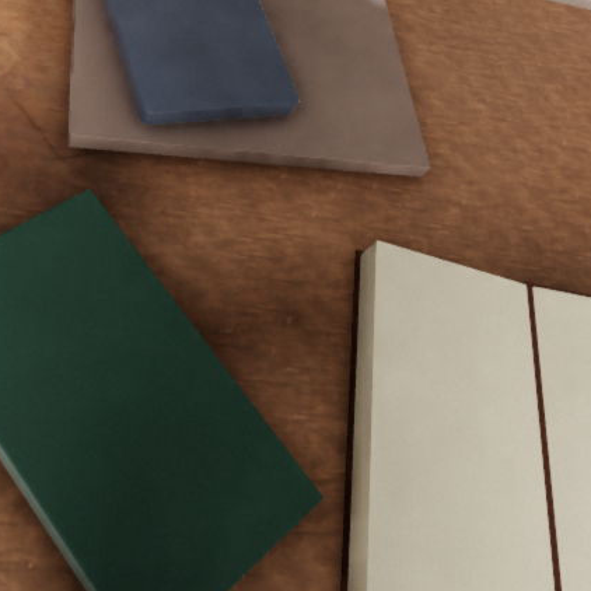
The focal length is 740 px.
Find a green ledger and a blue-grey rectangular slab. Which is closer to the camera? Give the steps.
Green ledger: at (219, 481), depth ≈ 34.0 cm
Blue-grey rectangular slab: at (228, 59), depth ≈ 46.3 cm
Compare the depths: 34.0 < 46.3
Closer: green ledger
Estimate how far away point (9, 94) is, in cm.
43.2
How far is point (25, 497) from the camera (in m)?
0.331
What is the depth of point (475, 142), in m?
0.535
